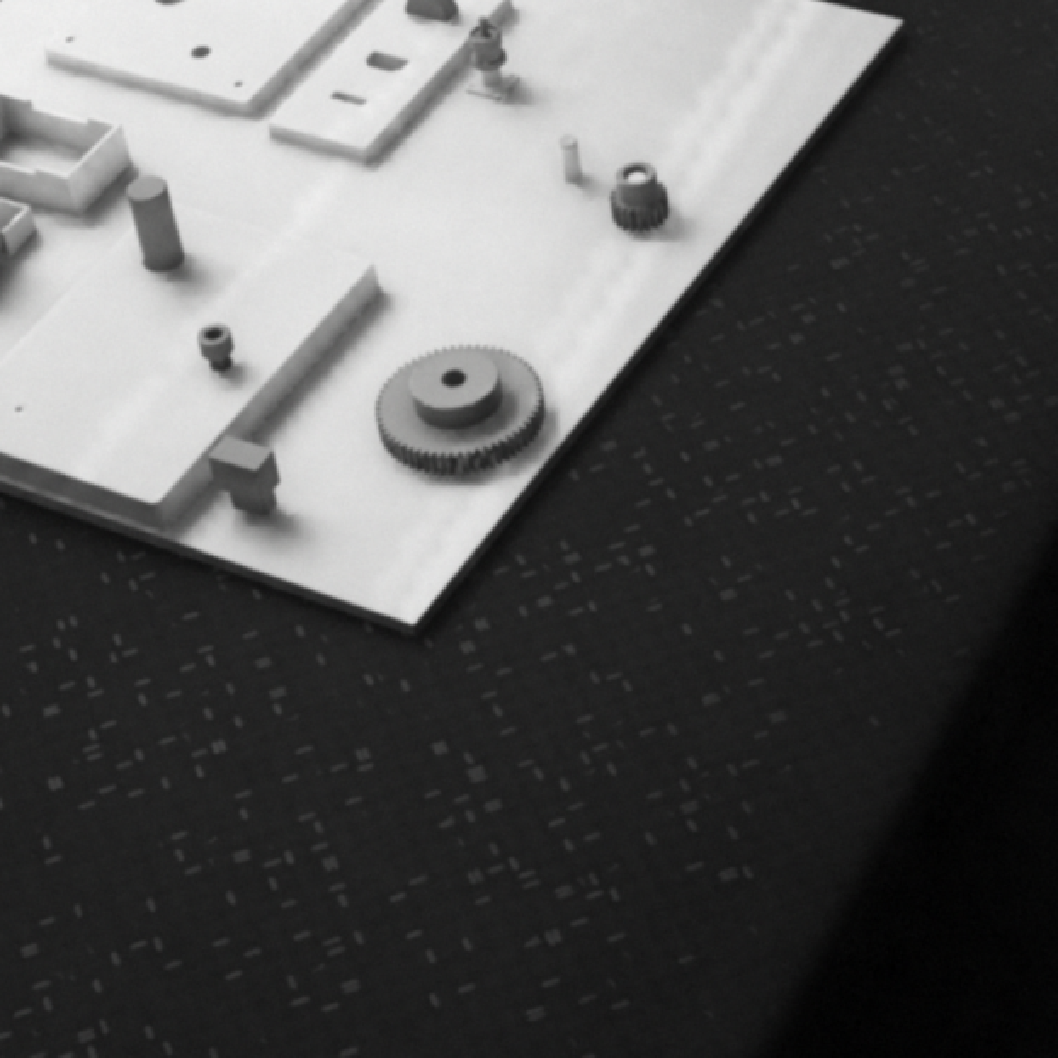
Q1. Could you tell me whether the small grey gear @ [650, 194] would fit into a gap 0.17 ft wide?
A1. yes

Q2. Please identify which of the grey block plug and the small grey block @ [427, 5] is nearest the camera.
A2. the grey block plug

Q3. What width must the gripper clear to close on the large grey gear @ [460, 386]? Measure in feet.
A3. 0.2 ft

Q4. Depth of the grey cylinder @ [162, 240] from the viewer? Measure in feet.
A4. 4.5 ft

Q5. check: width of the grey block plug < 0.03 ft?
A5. no

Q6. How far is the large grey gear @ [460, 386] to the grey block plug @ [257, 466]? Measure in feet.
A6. 0.3 ft

